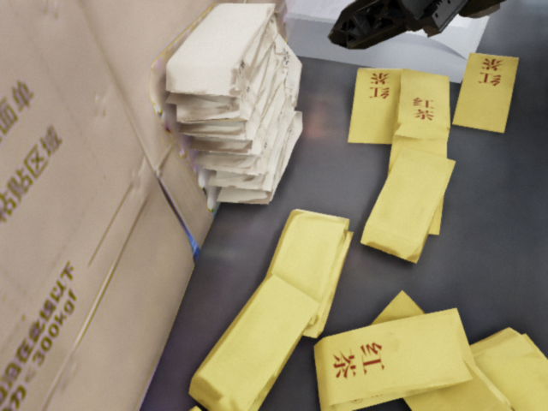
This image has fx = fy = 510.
The yellow sachet at (253, 346) closer than the point at (15, 174)? Reply YES or NO. Answer: NO
The point at (316, 409) and the point at (499, 222): which one is nearer to the camera? Answer: the point at (316, 409)
How far away from the viewer does the point at (478, 128) sit? Answer: 0.583 metres
Guess how far the white sachet at (226, 27) is from the lens. Answer: 0.439 metres
quick check: the point at (99, 238) or the point at (327, 265) closer to cam? Answer: the point at (99, 238)
how far is it the point at (499, 222) to the white sachet at (226, 27) Answer: 0.320 metres
